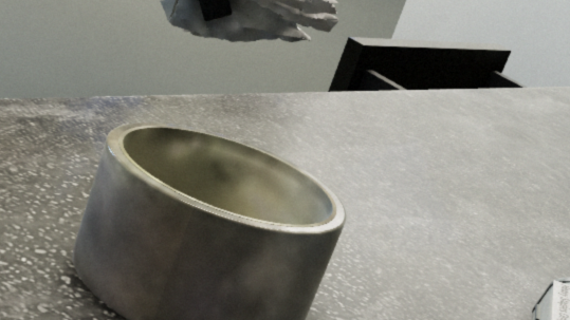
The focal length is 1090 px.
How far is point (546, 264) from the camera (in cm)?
55.1
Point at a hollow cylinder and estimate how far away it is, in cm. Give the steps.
Pixel: (246, 251)
Opposite edges: (89, 194), (319, 285)
Apparent size = sqrt((319 - 89)^2 + (285 - 194)^2) = 247 px
Actual size: about 8.4 cm
Distance = focal length * actual size / apparent size = 1090 * 8.4 / 247 = 37.1 cm
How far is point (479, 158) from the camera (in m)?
0.681
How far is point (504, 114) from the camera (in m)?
0.808
